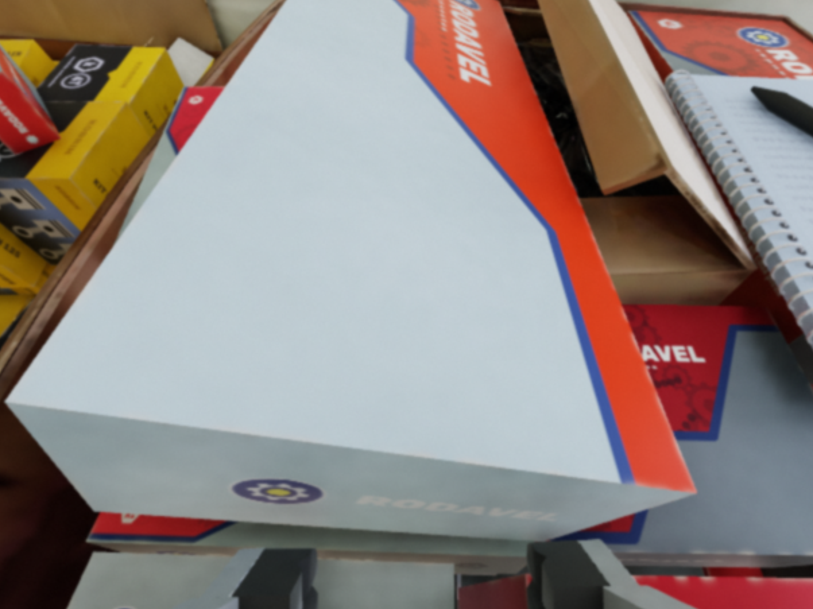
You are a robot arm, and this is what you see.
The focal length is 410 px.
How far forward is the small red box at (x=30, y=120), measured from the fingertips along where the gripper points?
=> 0.134 metres
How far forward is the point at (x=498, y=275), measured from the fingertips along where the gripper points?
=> 0.021 metres
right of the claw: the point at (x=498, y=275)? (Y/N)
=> Y
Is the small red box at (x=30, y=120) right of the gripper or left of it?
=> left
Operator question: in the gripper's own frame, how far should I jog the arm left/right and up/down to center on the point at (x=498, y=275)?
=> right by 0.020 metres, up by 0.065 metres
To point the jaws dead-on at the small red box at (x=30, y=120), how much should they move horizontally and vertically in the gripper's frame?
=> left by 0.210 metres, up by 0.161 metres
